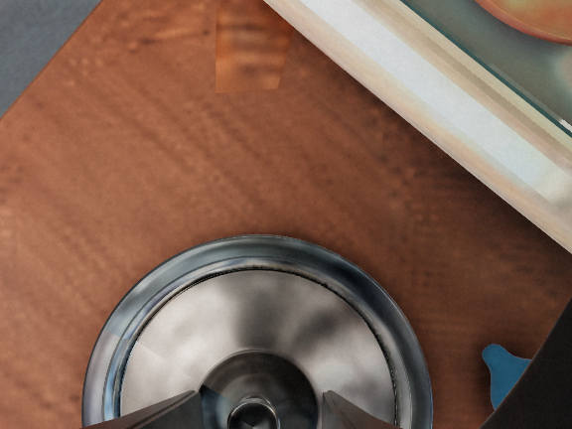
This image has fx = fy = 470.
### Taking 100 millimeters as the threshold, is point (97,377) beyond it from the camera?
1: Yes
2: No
1: Yes

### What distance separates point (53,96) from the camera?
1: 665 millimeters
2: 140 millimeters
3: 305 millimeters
2: 140 millimeters

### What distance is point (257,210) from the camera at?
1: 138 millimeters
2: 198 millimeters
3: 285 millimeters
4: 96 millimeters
1: 138 millimeters

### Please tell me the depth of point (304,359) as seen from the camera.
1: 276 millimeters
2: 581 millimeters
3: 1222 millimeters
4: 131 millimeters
4: 131 millimeters

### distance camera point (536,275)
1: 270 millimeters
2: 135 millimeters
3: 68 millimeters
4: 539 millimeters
2: 135 millimeters

